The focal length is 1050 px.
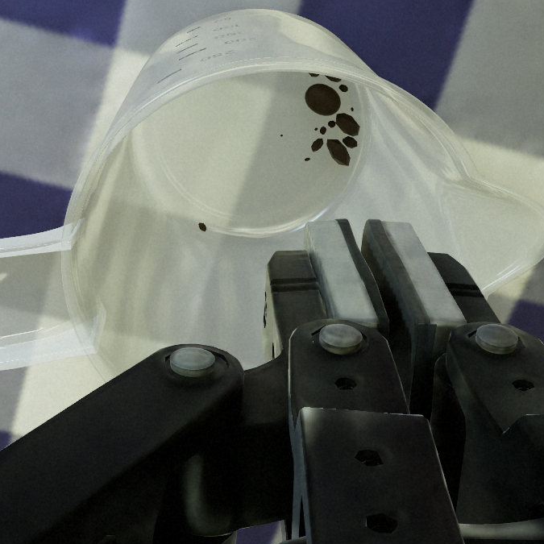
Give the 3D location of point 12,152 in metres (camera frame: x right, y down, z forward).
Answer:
(-0.069, -0.032, 0.276)

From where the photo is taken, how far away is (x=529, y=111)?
286 millimetres

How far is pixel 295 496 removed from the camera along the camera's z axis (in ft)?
0.359

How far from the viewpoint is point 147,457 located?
4.11 inches

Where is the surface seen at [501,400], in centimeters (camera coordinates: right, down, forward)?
(2.5, 1.4, 11.8)

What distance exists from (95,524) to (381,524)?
0.027m

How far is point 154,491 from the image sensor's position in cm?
10.8

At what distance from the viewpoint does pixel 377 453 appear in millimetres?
99

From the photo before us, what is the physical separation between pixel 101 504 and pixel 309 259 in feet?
0.225

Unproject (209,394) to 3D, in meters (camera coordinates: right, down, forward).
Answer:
(-0.007, 0.013, 0.114)

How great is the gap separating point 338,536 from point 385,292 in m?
0.069

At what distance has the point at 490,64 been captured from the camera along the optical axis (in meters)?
0.279

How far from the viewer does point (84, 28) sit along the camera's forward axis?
0.866ft

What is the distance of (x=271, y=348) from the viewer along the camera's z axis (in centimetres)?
15.0

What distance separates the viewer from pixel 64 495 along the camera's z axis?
0.098 metres
